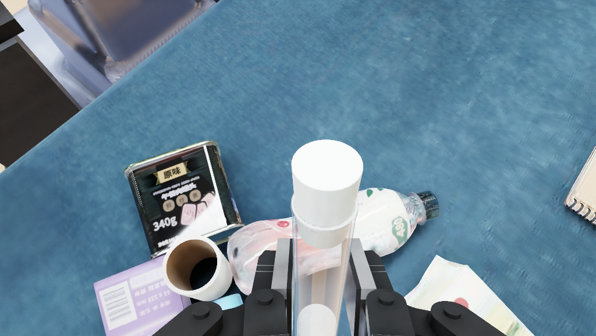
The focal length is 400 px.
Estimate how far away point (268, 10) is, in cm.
52.8
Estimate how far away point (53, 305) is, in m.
0.383
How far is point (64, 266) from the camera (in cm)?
39.7
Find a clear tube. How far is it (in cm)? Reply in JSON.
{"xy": [323, 292], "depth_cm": 14.1}
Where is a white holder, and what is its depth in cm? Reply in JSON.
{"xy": [201, 248], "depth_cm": 35.9}
